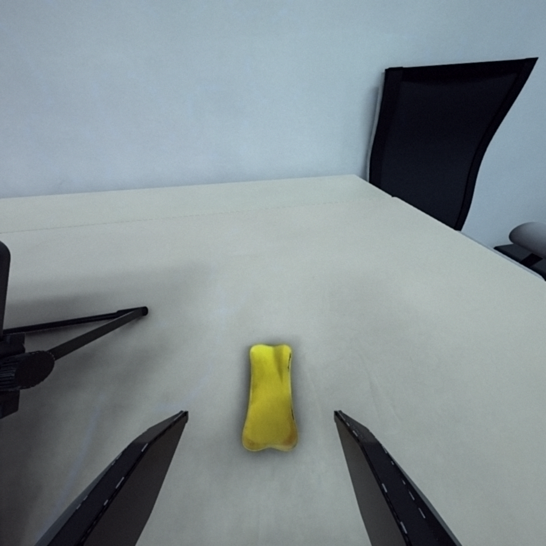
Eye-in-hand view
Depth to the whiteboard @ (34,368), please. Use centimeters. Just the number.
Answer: 8.9
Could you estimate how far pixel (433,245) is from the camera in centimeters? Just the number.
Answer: 28.3
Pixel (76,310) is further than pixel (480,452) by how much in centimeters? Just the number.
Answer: 8.4
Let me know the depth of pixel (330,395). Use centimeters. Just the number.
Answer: 14.0
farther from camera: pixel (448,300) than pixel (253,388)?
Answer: yes
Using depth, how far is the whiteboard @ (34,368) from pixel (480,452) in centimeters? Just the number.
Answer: 28.5
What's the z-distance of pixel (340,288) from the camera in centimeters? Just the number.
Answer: 22.1
